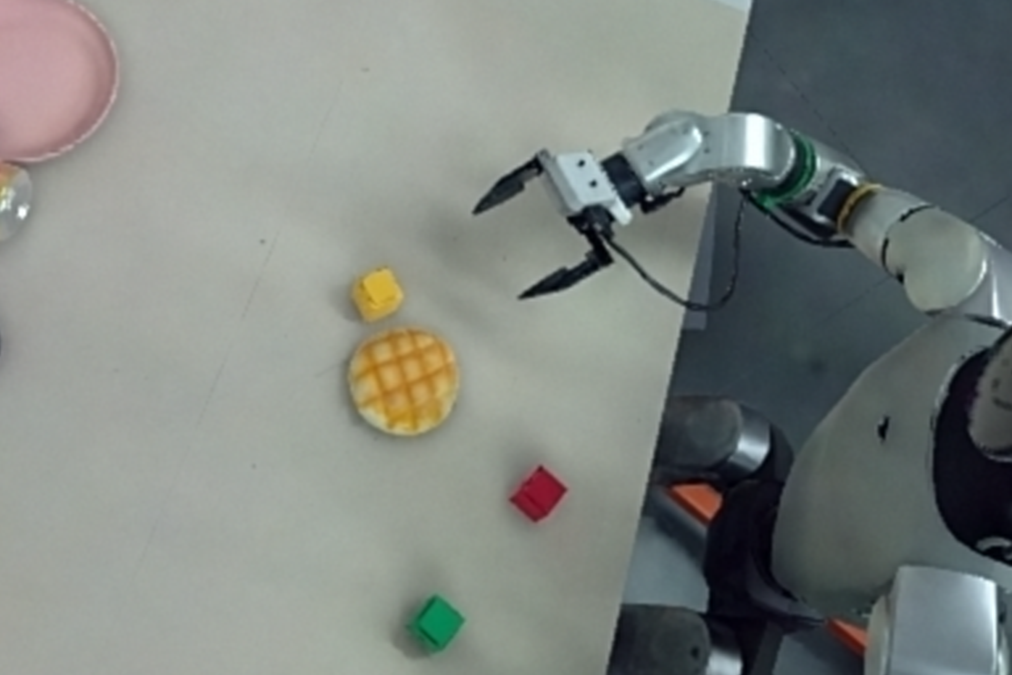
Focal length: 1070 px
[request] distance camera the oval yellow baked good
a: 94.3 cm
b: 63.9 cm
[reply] a
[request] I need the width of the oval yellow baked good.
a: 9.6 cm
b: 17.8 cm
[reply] a
